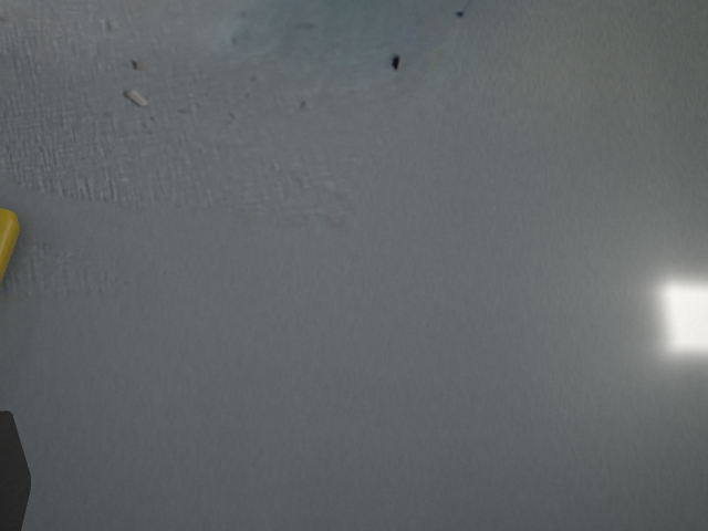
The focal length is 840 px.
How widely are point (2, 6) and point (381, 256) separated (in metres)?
0.290

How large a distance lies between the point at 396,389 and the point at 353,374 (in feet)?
0.085

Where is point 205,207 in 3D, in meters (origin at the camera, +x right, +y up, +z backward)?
(-0.089, 0.035, -0.500)

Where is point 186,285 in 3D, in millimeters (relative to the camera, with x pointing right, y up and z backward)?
(-96, -12, -479)

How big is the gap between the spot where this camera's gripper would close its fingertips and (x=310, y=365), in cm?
36.1

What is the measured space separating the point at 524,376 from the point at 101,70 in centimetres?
32.2

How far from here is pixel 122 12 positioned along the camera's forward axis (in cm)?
54.6

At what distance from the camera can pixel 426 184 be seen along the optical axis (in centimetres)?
53.0

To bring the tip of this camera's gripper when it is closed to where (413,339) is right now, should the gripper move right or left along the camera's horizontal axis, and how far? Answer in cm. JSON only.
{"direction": "right", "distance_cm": 3.0}

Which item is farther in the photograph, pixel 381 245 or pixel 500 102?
pixel 500 102

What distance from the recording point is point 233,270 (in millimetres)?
487

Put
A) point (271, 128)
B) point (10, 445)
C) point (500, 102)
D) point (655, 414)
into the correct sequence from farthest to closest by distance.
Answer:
point (500, 102) > point (271, 128) > point (655, 414) > point (10, 445)

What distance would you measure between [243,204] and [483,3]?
0.237 meters

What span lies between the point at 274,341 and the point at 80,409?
0.110 m

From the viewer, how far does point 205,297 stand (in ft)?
1.567

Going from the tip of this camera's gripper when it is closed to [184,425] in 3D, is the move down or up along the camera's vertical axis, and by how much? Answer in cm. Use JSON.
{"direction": "down", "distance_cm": 6.1}

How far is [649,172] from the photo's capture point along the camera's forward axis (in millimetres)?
560

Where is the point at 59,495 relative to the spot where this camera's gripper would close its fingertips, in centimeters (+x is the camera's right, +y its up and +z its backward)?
(-15.4, -9.2, -31.1)

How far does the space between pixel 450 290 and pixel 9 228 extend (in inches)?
9.99

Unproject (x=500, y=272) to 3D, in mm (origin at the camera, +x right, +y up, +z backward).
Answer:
(90, -4, -513)

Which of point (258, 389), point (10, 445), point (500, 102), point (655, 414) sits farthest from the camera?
point (500, 102)

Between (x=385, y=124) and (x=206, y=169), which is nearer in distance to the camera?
(x=206, y=169)

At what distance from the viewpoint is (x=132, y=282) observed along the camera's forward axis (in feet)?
1.556

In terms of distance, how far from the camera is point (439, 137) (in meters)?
0.545

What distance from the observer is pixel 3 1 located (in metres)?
0.535

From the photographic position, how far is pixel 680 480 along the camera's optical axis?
0.478 meters

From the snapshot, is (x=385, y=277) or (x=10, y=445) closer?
(x=10, y=445)
